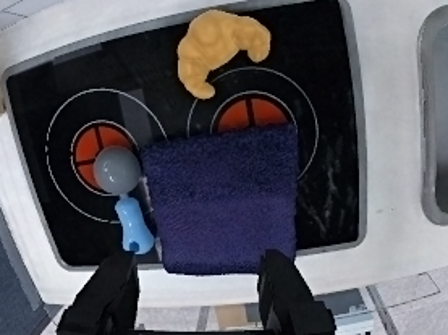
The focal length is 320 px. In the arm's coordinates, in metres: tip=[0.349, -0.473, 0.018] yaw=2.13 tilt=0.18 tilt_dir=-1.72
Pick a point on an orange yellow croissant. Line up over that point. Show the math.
Orange yellow croissant: pixel (204, 47)
Going straight down, the gripper lands at: (215, 196)
Offset right in the image: about -0.006 m
Offset up in the image: about 0.098 m
Image right, in the arm's axes = (cos(yaw), sin(yaw)) = (cos(2.13), sin(2.13)) = (-0.531, 0.848)
Image up, in the arm's axes = (-sin(yaw), cos(yaw)) = (-0.848, -0.531)
Move = offset right * image right + offset up * image up = -0.006 * (-0.531, 0.848) + 0.098 * (-0.848, -0.531) = (-0.080, -0.057) m
Goal = tip + move = (0.349, -0.473) + (-0.080, -0.057) = (0.269, -0.530) m
Distance to move = sqrt((-0.080)^2 + (-0.057)^2) = 0.098 m
Lined up before the move (within 0.02 m)? 0.098 >= 0.02, so no
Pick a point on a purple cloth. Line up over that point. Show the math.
Purple cloth: pixel (212, 204)
Going straight down, the gripper lands at: (215, 196)
Offset right in the image: about -0.001 m
Offset up in the image: about -0.006 m
Image right, in the arm's axes = (cos(yaw), sin(yaw)) = (cos(2.13), sin(2.13)) = (-0.531, 0.848)
Image up, in the arm's axes = (-sin(yaw), cos(yaw)) = (-0.848, -0.531)
Move = offset right * image right + offset up * image up = -0.001 * (-0.531, 0.848) + (-0.006) * (-0.848, -0.531) = (0.006, 0.002) m
Goal = tip + move = (0.349, -0.473) + (0.006, 0.002) = (0.355, -0.471) m
Distance to move = sqrt(0.006^2 + 0.002^2) = 0.006 m
Lined up before the move (within 0.02 m)? 0.006 < 0.02, so yes
